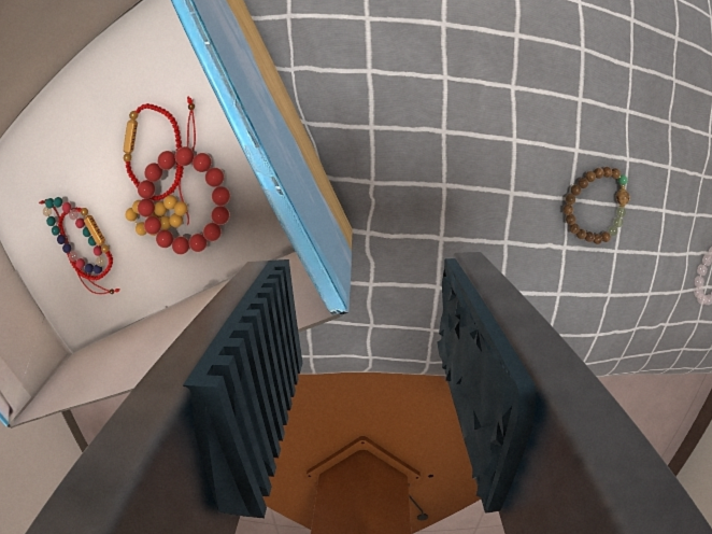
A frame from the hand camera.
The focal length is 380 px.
Q: What distance separates the yellow bead bracelet at (170,200) from the camera? Roughly is fine.
A: The yellow bead bracelet at (170,200) has a depth from the camera of 25 centimetres.
Q: Which is more close to camera, the brown bead bracelet at (622,197) or pixel (602,452)?
A: Checking the brown bead bracelet at (622,197) against pixel (602,452), the one with less depth is pixel (602,452).
Q: How far from the camera would you say the multicoloured bead bracelet at (73,256) is? Roughly is fine.
A: Relative to the camera, the multicoloured bead bracelet at (73,256) sits at a depth of 26 centimetres.
